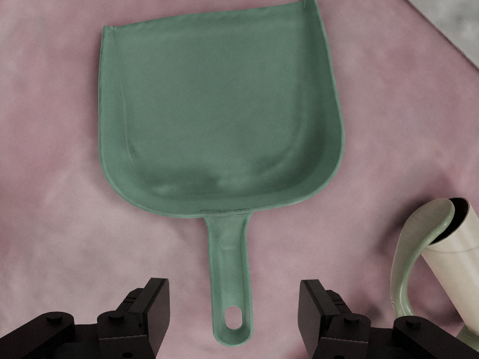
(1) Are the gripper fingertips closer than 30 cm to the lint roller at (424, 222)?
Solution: Yes
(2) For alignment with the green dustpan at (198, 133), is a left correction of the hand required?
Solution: Yes
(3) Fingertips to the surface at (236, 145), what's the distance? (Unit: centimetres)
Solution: roughly 10.8 cm
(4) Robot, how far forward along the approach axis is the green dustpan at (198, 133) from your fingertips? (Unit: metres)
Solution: That'd be 0.086 m.
